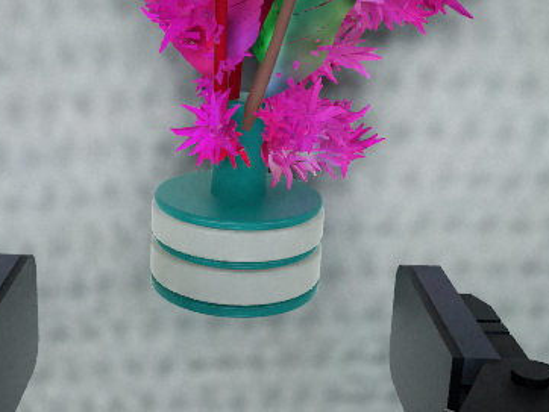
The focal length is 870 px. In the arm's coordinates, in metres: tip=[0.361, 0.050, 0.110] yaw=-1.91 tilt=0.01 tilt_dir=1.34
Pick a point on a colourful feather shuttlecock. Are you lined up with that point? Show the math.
Colourful feather shuttlecock: pixel (267, 226)
Spot straight below the gripper: (216, 270)
Gap right in the image ≈ 0.010 m
Gap up in the image ≈ 0.010 m
Image right, in the arm's axes = (cos(yaw), sin(yaw)) = (cos(-1.91), sin(-1.91)) = (-0.333, -0.943)
Image up, in the arm's axes = (-sin(yaw), cos(yaw)) = (0.943, -0.333)
Move = gap right · image right + gap up · image up = 0.010 · (-0.333, -0.943) + 0.010 · (0.943, -0.333) = (0.006, -0.013) m
Goal = tip + move = (0.361, 0.050) + (0.006, -0.013) = (0.367, 0.037) m
Distance to move = √(0.006² + (-0.013)²) = 0.014 m
Lined up (within 0.02 m)? 0.014 < 0.02, so yes
